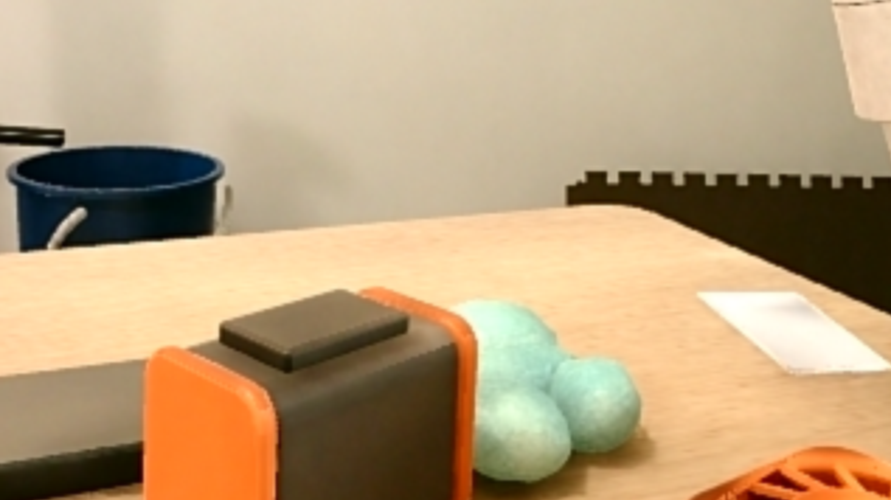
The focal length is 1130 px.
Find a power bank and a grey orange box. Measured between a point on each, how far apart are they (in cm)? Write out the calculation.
Power bank: pixel (94, 419), depth ~ 41.7 cm
Grey orange box: pixel (290, 405), depth ~ 32.1 cm
Offset across the image ~ 9.6 cm
Depth offset = 41.7 - 32.1 = 9.6 cm
Straight-line distance = sqrt(offset across the image**2 + depth offset**2) = sqrt(9.6**2 + 9.6**2) = 13.6 cm
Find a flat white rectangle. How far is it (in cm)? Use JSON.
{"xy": [777, 327], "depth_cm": 59.7}
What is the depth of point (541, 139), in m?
1.815
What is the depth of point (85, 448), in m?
0.395
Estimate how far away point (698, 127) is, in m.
1.853
